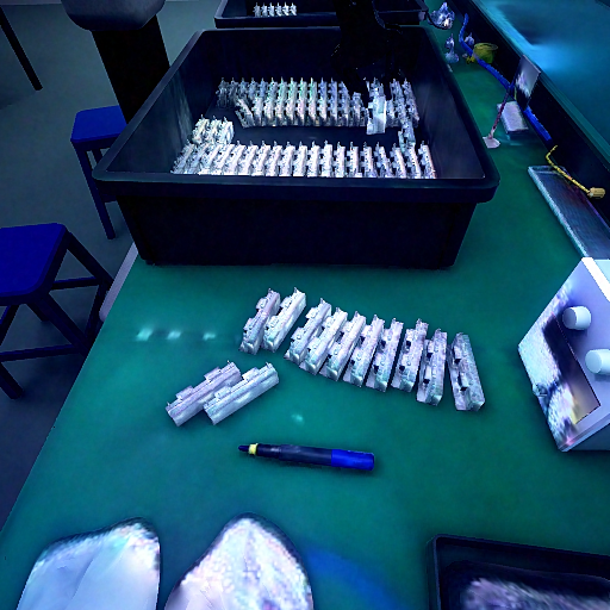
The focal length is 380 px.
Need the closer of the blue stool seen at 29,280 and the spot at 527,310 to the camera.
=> Should be the spot at 527,310.
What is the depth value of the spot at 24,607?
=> Depth: 0.32 m.
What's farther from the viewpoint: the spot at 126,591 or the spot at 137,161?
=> My answer is the spot at 137,161.
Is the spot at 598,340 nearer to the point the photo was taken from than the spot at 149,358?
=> Yes.
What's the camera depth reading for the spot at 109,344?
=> The depth is 0.50 m.
